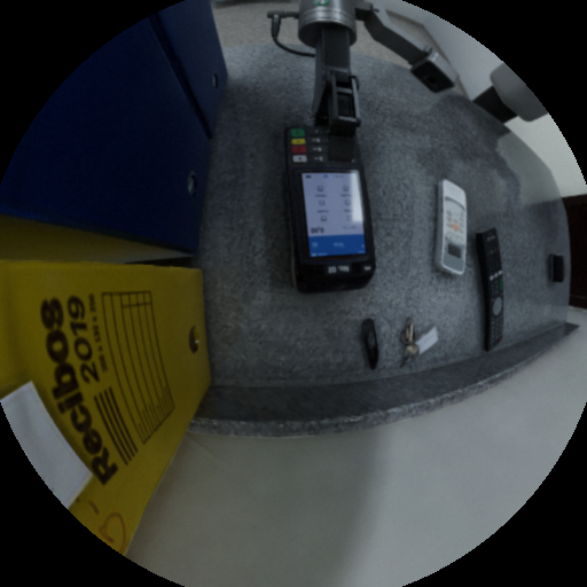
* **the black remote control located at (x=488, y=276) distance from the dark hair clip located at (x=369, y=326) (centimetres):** 22.0
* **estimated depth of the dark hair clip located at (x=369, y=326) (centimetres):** 24.6
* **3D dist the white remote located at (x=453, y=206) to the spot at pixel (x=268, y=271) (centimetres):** 26.9
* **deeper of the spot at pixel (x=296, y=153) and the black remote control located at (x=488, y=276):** black remote control located at (x=488, y=276)
